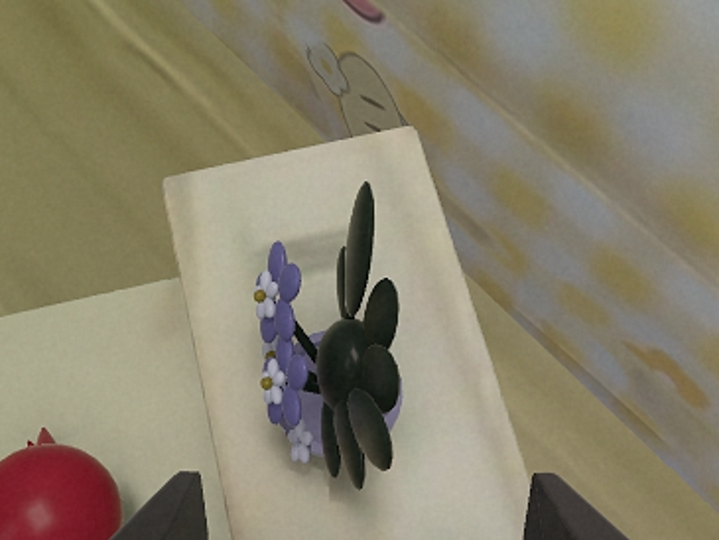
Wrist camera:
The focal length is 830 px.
Looking down the gripper's axis, how far ahead of the tips is pixel column 12, row 62 in centimeters? Return JSON.

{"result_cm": 33.4}

What's the lateral misalignment of pixel column 2, row 111 relative to the jaws in centimeters? Return JSON. Count left as positive.

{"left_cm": 17.0}

Q: lateral offset of pixel column 87, row 251 from the end effector's fingertips. [centimeters] Return JSON. Use signs: + is left.

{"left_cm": 12.1}

Relative to the gripper, how far over to the left or right is pixel column 12, row 62 in centimeters? Return JSON. Count left as positive.

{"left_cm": 16.9}

